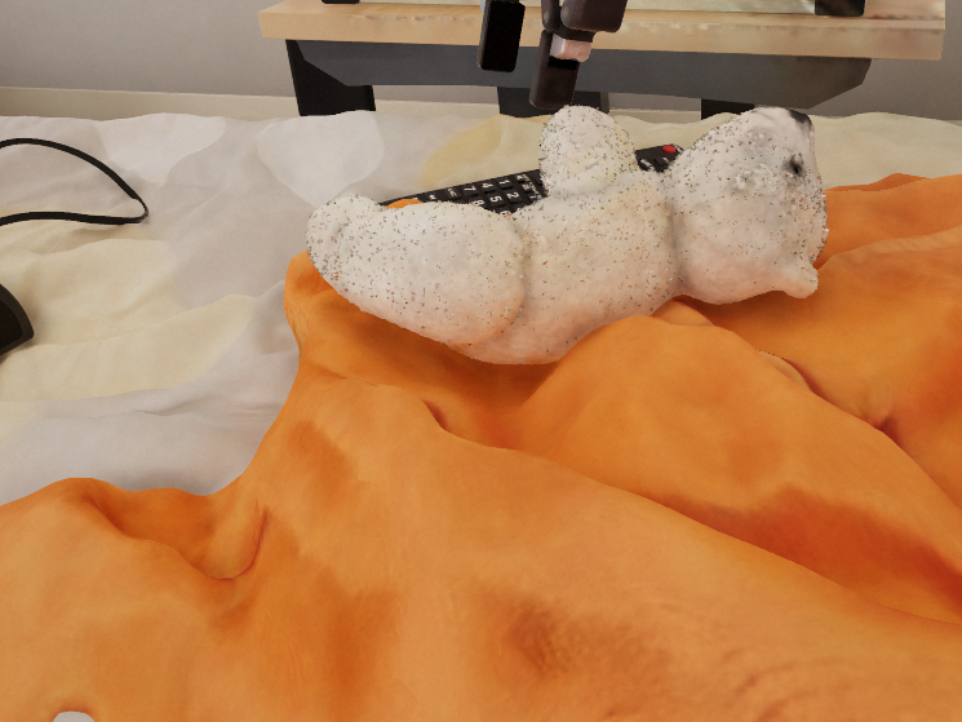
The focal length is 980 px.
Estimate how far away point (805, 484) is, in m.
0.253
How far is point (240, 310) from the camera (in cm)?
47.2
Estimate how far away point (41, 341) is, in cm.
50.2
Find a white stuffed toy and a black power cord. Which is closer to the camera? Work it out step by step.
White stuffed toy: pixel (488, 302), depth ≈ 32.7 cm
Black power cord: pixel (100, 220), depth ≈ 58.2 cm
Compare the depths: 32.7 < 58.2
Answer: white stuffed toy
